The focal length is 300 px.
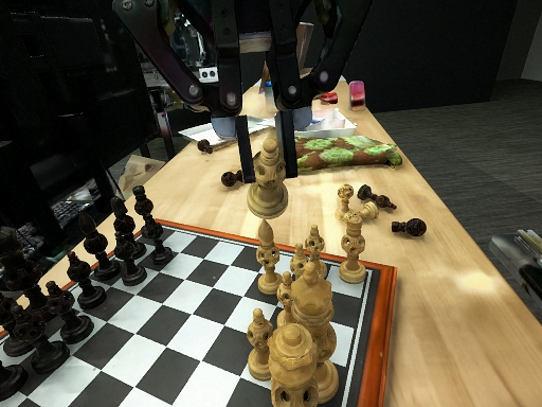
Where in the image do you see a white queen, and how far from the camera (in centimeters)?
(294, 342), 15.4 centimeters

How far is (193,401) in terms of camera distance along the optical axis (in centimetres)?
23.2

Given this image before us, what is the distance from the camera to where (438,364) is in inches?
10.38

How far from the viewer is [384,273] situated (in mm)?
337

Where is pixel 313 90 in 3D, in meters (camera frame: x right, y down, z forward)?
(0.023, -0.061, 0.161)

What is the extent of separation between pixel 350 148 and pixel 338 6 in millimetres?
555

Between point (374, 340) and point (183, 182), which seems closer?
point (374, 340)

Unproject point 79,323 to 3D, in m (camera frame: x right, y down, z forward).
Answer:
(-0.188, 0.118, 0.291)

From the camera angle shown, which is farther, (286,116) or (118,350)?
(118,350)

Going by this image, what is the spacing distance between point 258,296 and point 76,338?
7.10 inches

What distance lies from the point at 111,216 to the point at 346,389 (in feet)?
1.59

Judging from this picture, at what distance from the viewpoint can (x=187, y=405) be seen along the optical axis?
0.755ft

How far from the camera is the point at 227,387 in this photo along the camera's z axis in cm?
24.0

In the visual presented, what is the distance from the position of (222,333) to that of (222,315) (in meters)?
0.02

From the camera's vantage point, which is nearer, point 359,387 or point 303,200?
point 359,387

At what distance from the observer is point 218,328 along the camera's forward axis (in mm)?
291

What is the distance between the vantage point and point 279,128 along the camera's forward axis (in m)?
0.16

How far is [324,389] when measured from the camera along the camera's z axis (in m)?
0.22
